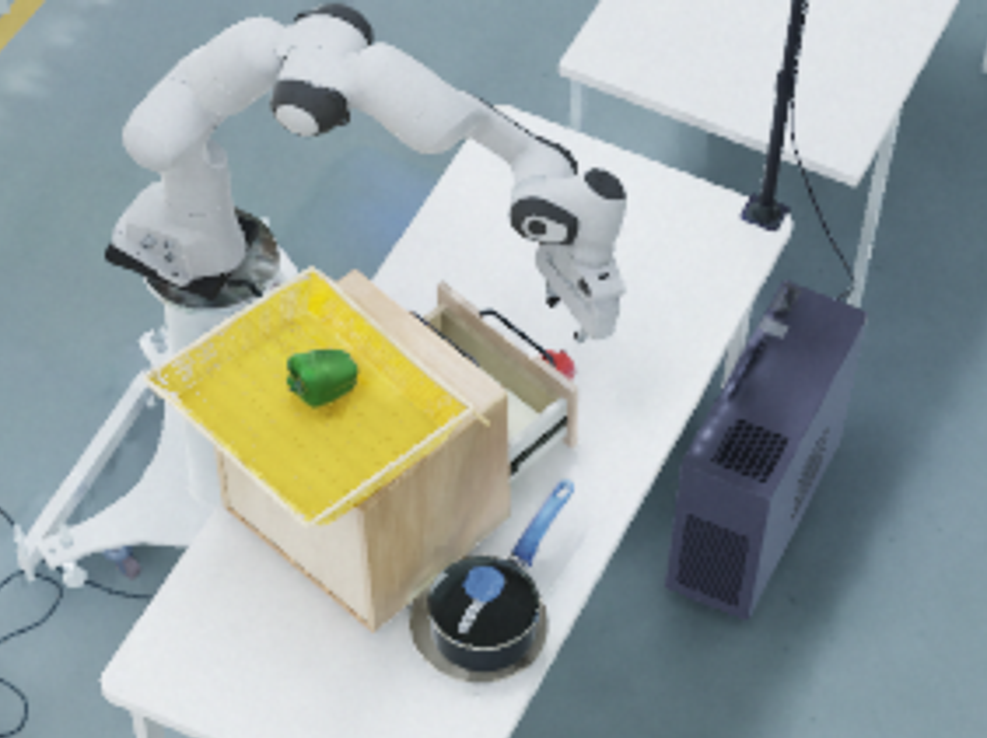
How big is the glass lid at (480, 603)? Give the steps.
True size ≈ 17.0 cm
Edge pixels: (427, 603), (539, 603)
Apparent size = 539 − 427 = 112 px
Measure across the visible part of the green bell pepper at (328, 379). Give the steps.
True size ≈ 10.1 cm
Edge pixels: (287, 379), (357, 379)
Apparent size = 357 − 287 = 70 px
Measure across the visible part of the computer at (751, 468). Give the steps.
True size ≈ 64.1 cm
Edge pixels: (686, 596), (838, 301)
Apparent size = √((838 − 686)² + (596 − 301)²) = 332 px
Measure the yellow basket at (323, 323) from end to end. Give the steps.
True size ≈ 35.4 cm
Edge pixels: (227, 320), (398, 475)
Apparent size = √((398 − 227)² + (475 − 320)²) = 231 px
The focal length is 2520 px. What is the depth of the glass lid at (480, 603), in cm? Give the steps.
Distance = focal length × true size ÷ apparent size = 2520 × 17.0 ÷ 112 = 382.5 cm
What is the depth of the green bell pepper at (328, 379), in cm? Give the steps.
Distance = focal length × true size ÷ apparent size = 2520 × 10.1 ÷ 70 = 363.6 cm
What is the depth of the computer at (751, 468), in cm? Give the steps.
Distance = focal length × true size ÷ apparent size = 2520 × 64.1 ÷ 332 = 486.5 cm
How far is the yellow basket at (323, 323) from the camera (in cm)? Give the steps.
Distance = focal length × true size ÷ apparent size = 2520 × 35.4 ÷ 231 = 386.2 cm
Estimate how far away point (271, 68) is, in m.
3.801
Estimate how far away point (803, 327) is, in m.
4.798
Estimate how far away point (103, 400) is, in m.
5.061
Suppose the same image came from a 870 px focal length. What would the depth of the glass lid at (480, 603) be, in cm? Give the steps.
Distance = focal length × true size ÷ apparent size = 870 × 17.0 ÷ 112 = 132.1 cm
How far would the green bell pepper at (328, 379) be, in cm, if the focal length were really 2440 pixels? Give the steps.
Distance = focal length × true size ÷ apparent size = 2440 × 10.1 ÷ 70 = 352.1 cm
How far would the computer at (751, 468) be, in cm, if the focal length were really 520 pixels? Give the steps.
Distance = focal length × true size ÷ apparent size = 520 × 64.1 ÷ 332 = 100.4 cm
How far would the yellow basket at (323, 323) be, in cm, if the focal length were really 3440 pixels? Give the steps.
Distance = focal length × true size ÷ apparent size = 3440 × 35.4 ÷ 231 = 527.2 cm
